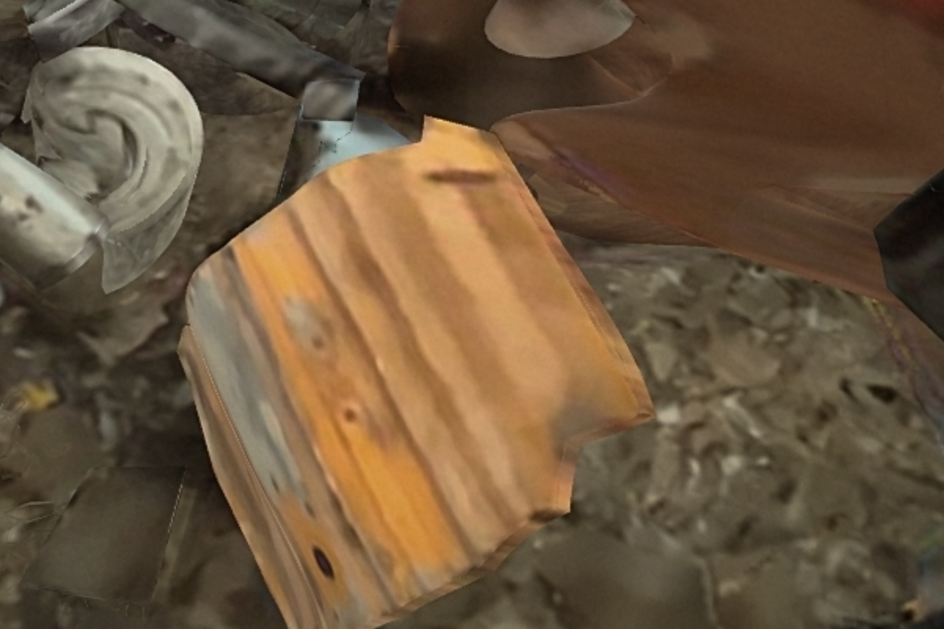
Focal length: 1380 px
Comparing the pale curved metal housing at <132, 180> and the orange corrugated sheet at <395, 342>, the smaller distance from the camera belongs to the orange corrugated sheet.
The true width of the pale curved metal housing at <132, 180> is 8 cm.
